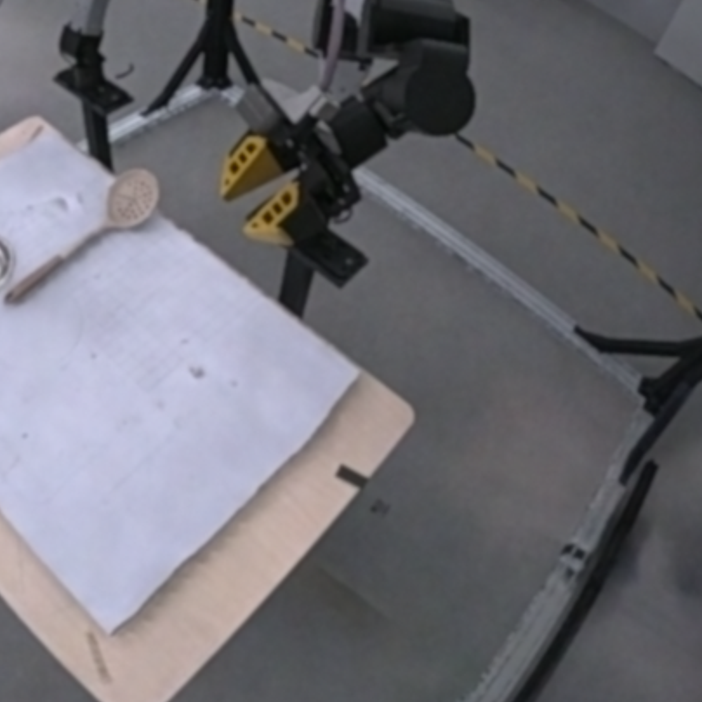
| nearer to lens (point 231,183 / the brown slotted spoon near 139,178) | point 231,183 |
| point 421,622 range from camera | 4 feet |
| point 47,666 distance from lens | 3 feet |
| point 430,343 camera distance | 6 feet |
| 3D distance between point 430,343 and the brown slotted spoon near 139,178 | 3 feet |
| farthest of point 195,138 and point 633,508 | point 195,138 |
